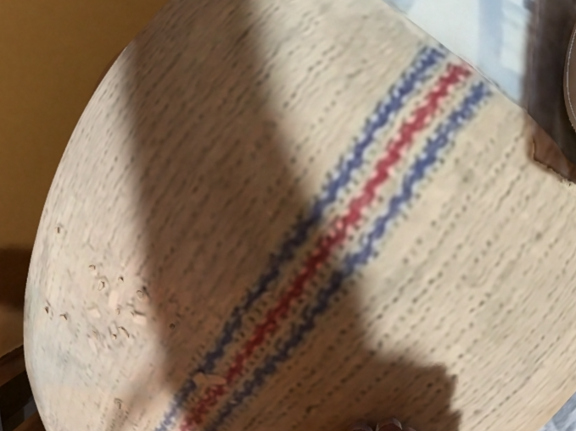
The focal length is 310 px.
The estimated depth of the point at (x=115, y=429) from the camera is 130 mm.
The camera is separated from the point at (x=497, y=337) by 93 mm.
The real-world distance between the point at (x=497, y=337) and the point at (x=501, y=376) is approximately 20 mm.
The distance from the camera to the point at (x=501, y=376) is 93 mm.
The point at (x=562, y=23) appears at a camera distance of 81 mm.
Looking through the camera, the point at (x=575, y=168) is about 83 mm away.
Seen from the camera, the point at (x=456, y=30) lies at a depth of 92 mm.
